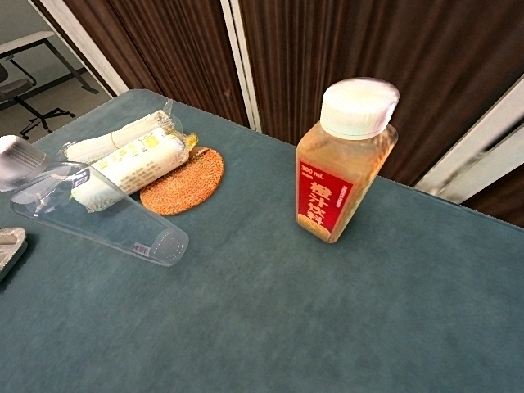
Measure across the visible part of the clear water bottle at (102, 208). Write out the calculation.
Physical span ≈ 5.0 cm
Opposite edges: (91, 240), (112, 181)
Span in pixels = √((112 − 91)² + (240 − 181)²) = 63 px
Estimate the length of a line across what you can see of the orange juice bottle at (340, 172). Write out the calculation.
Physical span ≈ 5.7 cm
Opposite edges: (297, 147), (368, 189)
Span in pixels = √((368 − 297)² + (189 − 147)²) = 82 px
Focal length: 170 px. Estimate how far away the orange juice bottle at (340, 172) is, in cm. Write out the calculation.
Depth = focal length × physical span / span in pixels = 170 × 5.7 / 82 = 11.8 cm
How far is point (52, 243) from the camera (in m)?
0.28
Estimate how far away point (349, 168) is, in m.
0.11
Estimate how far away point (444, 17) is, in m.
0.16
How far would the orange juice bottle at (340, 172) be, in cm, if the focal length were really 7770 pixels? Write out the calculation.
Depth = focal length × physical span / span in pixels = 7770 × 5.7 / 82 = 540.1 cm
